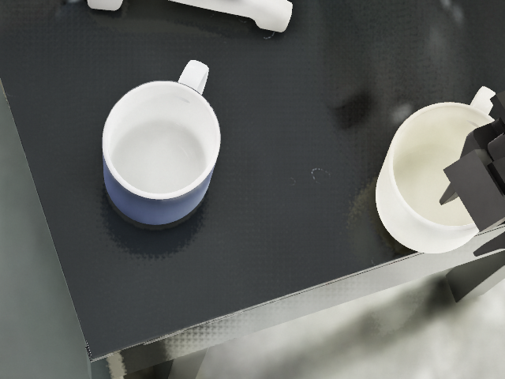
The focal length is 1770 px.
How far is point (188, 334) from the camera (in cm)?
123.8
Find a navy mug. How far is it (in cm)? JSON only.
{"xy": [142, 148], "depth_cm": 122.5}
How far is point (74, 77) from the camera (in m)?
1.239
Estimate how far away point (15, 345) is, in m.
1.727
